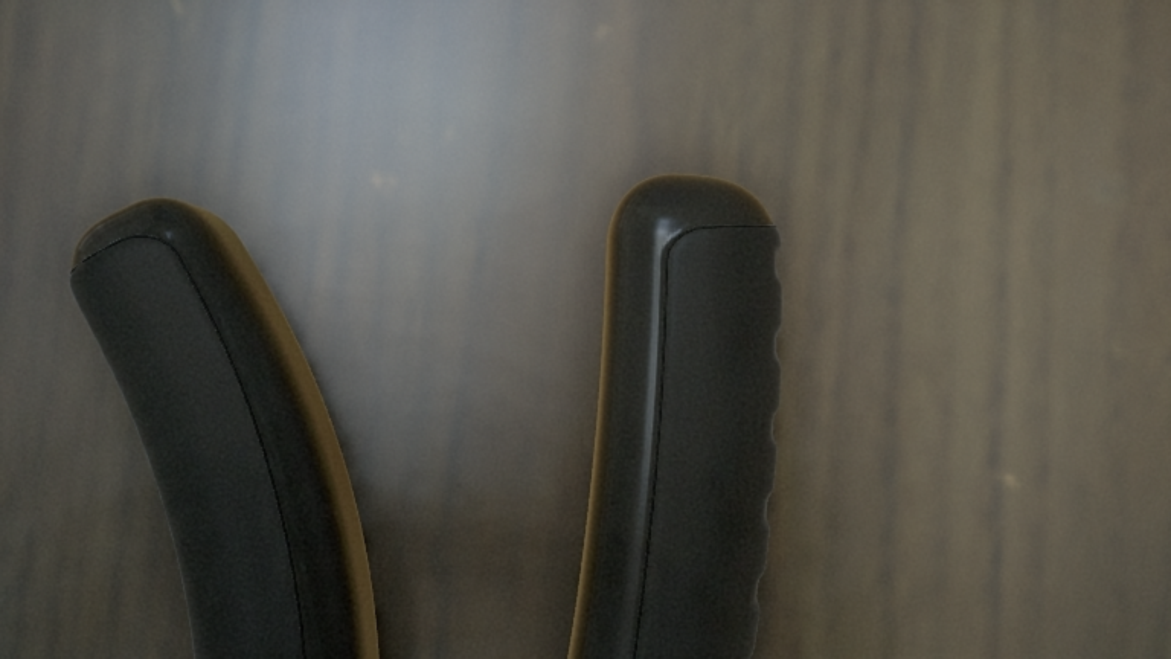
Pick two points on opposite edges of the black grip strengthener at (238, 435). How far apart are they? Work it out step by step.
Actual size ≈ 2.1 cm
Endpoints: (151, 465), (326, 407)
Size in the image = √((326 - 151)² + (465 - 407)²) = 184 px
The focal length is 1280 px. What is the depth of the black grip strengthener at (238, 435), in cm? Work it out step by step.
Distance = focal length × actual size / size in the image = 1280 × 2.1 / 184 = 14.6 cm
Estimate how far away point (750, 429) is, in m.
0.146
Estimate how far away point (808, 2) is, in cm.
16.6
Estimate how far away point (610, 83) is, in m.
0.166
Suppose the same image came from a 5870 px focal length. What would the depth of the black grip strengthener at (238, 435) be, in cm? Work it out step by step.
Distance = focal length × actual size / size in the image = 5870 × 2.1 / 184 = 67.0 cm
